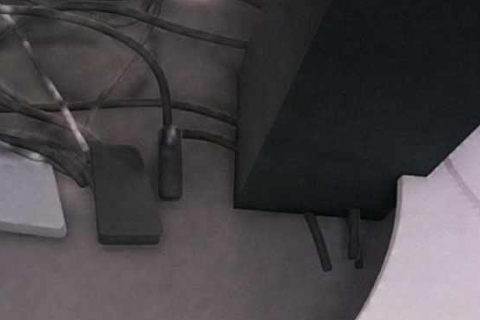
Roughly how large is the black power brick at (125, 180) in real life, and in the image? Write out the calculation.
Actual span ≈ 9.1 cm
Opposite edges: (122, 144), (131, 245)
Span in the image = √((131 − 122)² + (245 − 144)²) = 101 px
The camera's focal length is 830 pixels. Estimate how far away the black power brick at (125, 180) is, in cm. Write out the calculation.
Distance from the camera = focal length × actual span / span in the image = 830 × 9.1 / 101 = 74.8 cm
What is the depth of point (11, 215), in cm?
71.1
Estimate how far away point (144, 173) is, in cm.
73.6
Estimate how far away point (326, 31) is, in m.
0.473
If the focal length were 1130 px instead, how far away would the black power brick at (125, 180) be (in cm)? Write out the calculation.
Distance from the camera = focal length × actual span / span in the image = 1130 × 9.1 / 101 = 101.8 cm
